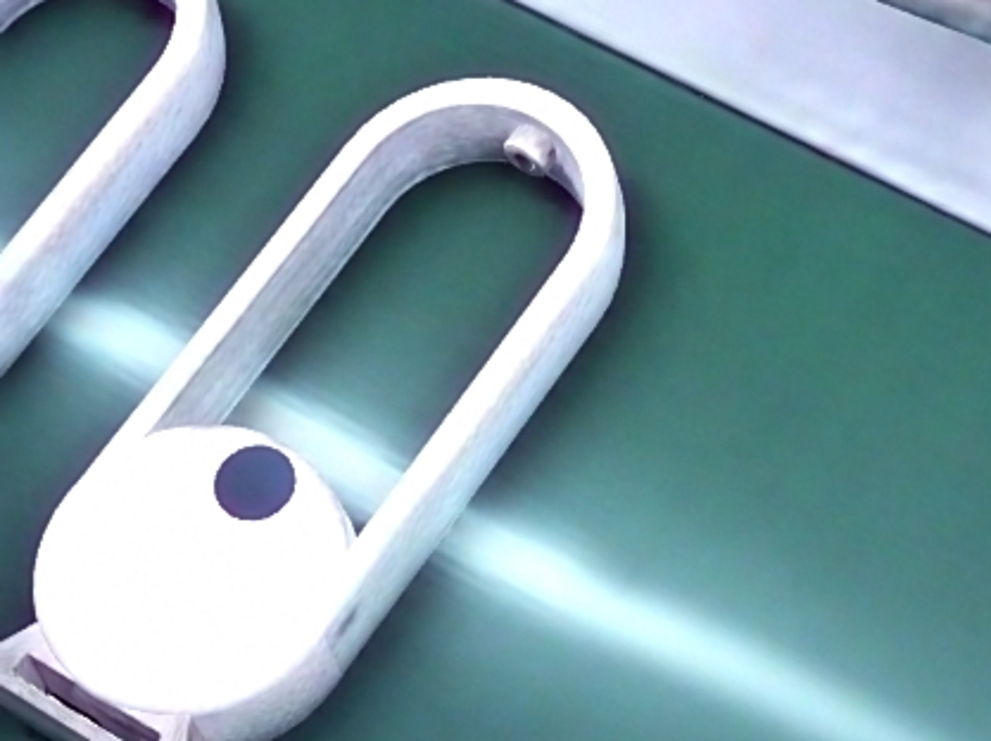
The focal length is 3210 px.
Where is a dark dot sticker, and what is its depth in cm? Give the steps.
Position in the image: (243, 495)
Edges: (213, 482), (297, 482)
Apparent size = 297 - 213 = 84 px
Actual size ≈ 1.4 cm
Distance from the camera = focal length · actual size / apparent size = 3210 · 1.4 / 84 = 53.5 cm
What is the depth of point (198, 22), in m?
0.590
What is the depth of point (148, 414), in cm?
54.9
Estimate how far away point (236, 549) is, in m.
0.535
